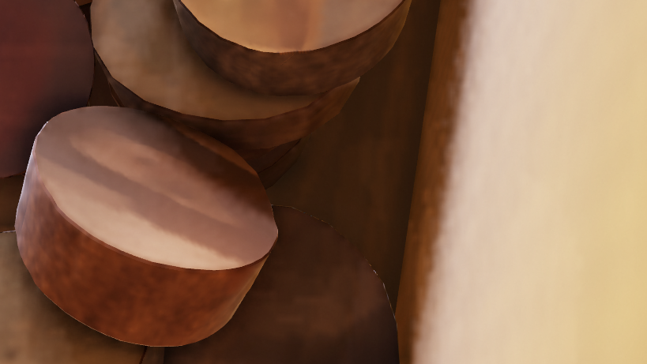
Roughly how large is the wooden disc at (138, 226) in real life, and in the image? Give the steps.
Physical size ≈ 4.6 cm
Edges: (26, 170), (253, 283)
Apparent size = √((253 − 26)² + (283 − 170)²) = 254 px
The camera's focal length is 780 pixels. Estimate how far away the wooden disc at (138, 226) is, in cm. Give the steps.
Depth = focal length × physical size / apparent size = 780 × 4.6 / 254 = 14.1 cm
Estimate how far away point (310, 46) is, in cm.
15.1
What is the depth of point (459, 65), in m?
0.167
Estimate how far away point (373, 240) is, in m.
0.231
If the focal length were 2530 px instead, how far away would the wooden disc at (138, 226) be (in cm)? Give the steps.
Depth = focal length × physical size / apparent size = 2530 × 4.6 / 254 = 45.8 cm
